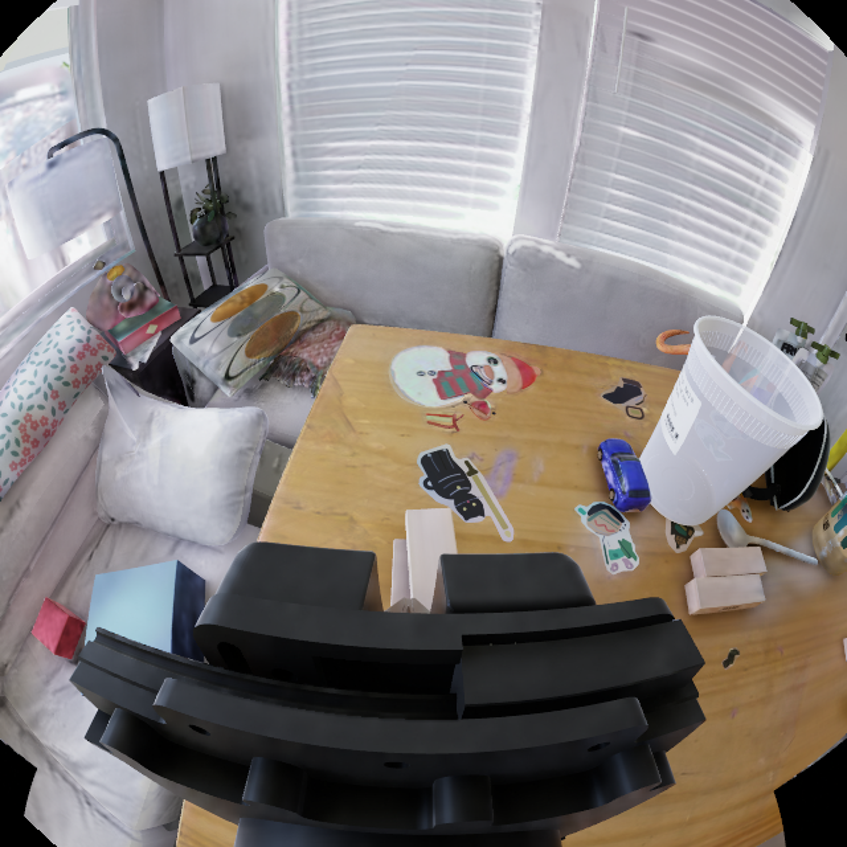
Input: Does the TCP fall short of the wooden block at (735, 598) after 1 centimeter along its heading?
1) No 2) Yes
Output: 2)
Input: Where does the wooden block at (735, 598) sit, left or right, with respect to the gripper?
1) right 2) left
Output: 1)
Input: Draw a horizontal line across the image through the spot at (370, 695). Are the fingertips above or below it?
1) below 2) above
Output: 2)
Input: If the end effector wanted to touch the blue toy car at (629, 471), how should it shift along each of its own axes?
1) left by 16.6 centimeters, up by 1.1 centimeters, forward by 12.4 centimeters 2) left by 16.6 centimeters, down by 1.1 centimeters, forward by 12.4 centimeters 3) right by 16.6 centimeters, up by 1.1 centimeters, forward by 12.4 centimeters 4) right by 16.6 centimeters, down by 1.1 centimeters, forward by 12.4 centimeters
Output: 4)
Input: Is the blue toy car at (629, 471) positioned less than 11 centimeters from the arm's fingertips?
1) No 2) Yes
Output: 1)
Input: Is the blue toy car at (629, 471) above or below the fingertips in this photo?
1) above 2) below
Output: 1)
